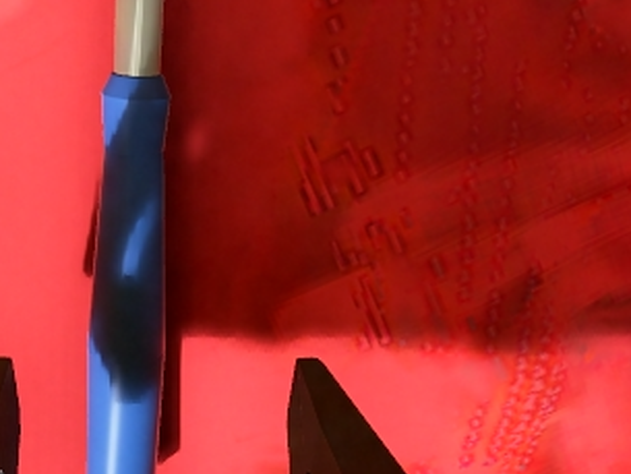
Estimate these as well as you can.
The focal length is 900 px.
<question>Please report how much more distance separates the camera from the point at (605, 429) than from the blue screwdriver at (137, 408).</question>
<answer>That's about 25 millimetres.</answer>
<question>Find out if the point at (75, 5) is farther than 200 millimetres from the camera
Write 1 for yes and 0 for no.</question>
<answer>0</answer>
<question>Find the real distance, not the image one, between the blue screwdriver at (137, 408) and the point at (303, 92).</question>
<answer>It comes to 55 millimetres.</answer>
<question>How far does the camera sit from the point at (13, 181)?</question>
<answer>It's roughly 131 millimetres from the lens.</answer>
